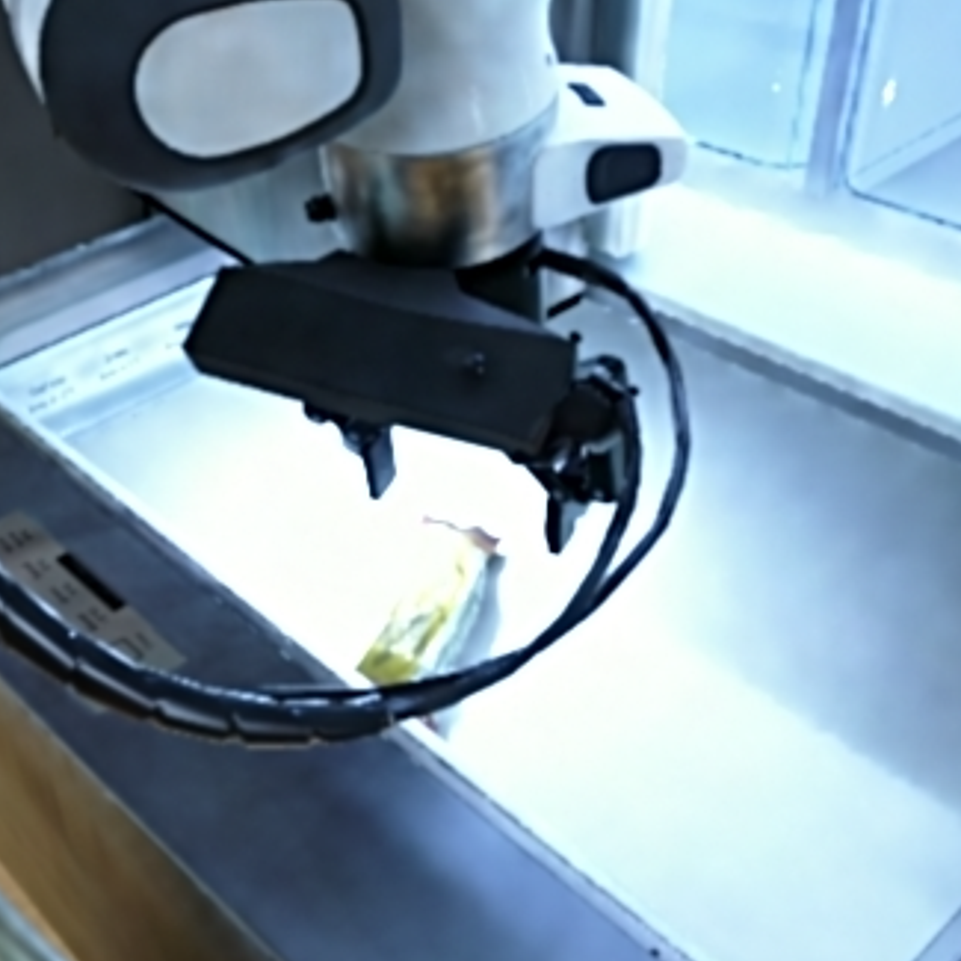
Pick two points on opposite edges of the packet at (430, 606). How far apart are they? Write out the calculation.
Physical size: about 4.5 cm
Edge pixels: (399, 592), (469, 624)
Size in the image = sqrt((469 - 399)^2 + (624 - 592)^2) = 77 px
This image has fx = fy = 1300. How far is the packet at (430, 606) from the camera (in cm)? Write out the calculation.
Distance from the camera = focal length * physical size / size in the image = 1300 * 4.5 / 77 = 76.0 cm
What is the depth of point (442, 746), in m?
0.615
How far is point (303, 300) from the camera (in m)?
0.462
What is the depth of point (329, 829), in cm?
48.2
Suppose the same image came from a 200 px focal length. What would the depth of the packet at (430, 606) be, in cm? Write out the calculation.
Distance from the camera = focal length * physical size / size in the image = 200 * 4.5 / 77 = 11.7 cm
